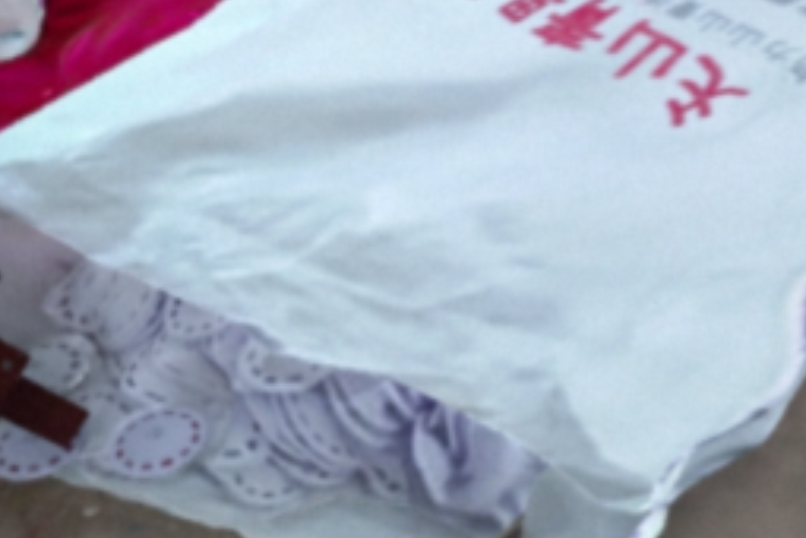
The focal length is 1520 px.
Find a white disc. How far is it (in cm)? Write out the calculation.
Location: (175, 444)
Edge pixels: (110, 443), (204, 443)
Apparent span = 204 − 110 = 94 px
True span ≈ 5.2 cm
Distance from the camera = focal length × true span ÷ apparent span = 1520 × 5.2 ÷ 94 = 84.1 cm
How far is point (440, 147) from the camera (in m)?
0.814
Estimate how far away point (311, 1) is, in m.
0.871
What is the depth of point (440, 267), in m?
0.746
